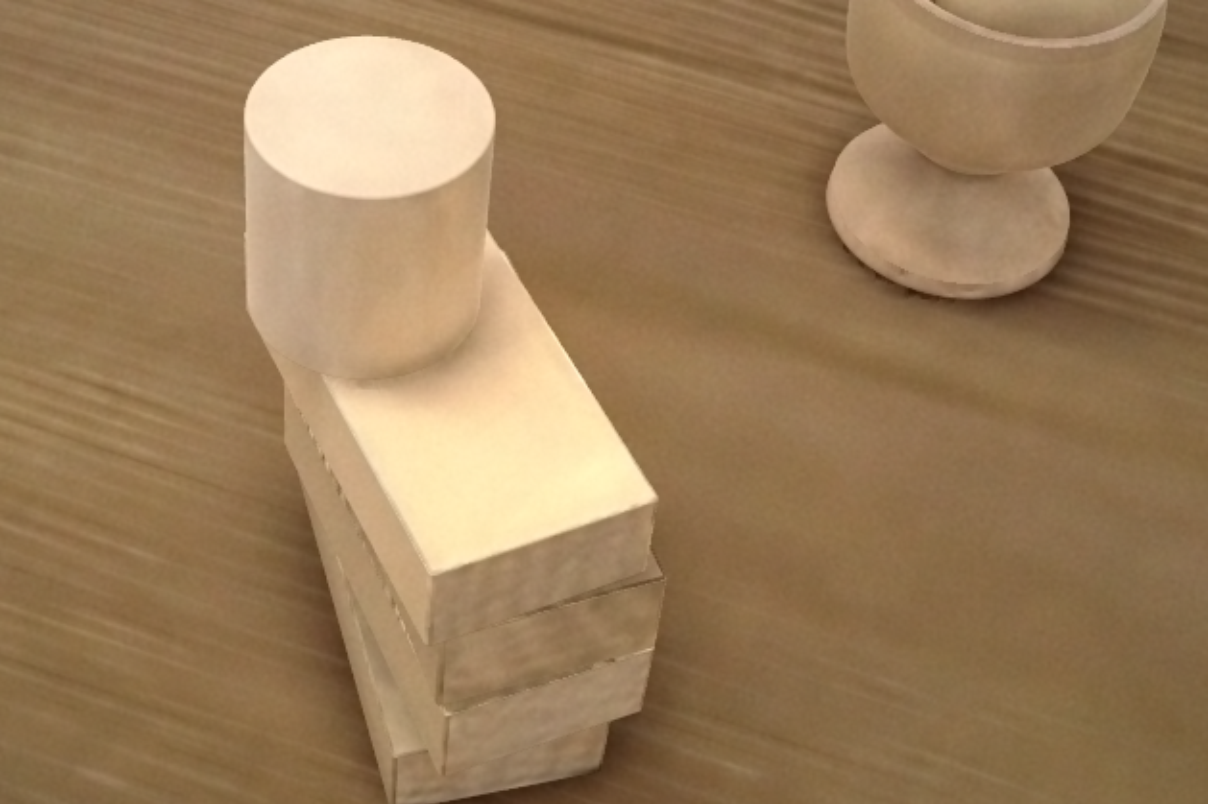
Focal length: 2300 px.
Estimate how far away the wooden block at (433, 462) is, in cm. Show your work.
Physical size ≈ 3.3 cm
Edge pixels: (351, 506), (585, 382)
Size in pixels = √((585 − 351)² + (506 − 382)²) = 265 px
Depth = focal length × physical size ÷ size in pixels = 2300 × 3.3 ÷ 265 = 28.6 cm
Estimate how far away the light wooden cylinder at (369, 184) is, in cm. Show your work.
Physical size ≈ 4.1 cm
Edge pixels: (369, 36), (369, 379)
Size in pixels = 379 − 36 = 343 px
Depth = focal length × physical size ÷ size in pixels = 2300 × 4.1 ÷ 343 = 27.5 cm
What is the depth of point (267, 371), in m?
0.360
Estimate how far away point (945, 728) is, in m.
0.327
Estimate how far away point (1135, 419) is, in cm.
36.9
